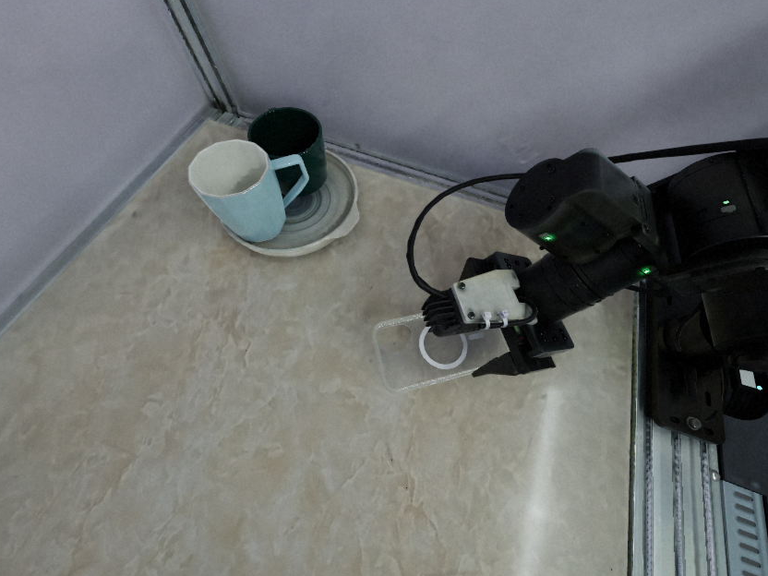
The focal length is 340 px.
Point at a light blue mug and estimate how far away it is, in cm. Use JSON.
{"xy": [233, 184], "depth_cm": 42.8}
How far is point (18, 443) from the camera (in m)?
0.338
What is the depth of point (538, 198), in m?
0.235
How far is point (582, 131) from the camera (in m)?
0.460
